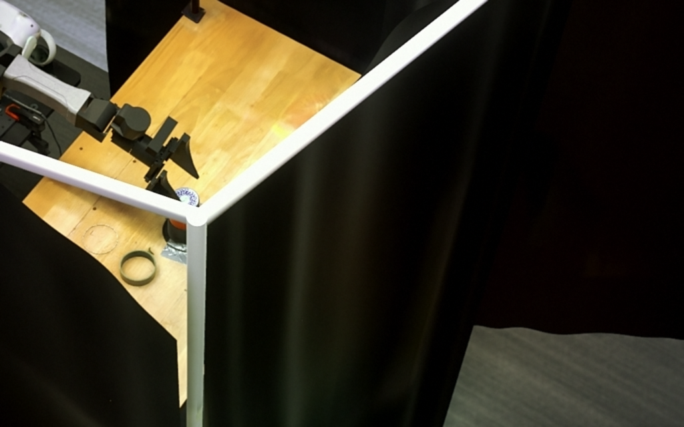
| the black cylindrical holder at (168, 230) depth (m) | 3.46 |
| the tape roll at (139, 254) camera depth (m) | 3.44 |
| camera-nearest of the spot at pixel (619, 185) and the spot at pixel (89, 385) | spot at pixel (89, 385) |
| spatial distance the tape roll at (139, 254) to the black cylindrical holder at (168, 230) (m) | 0.09 |
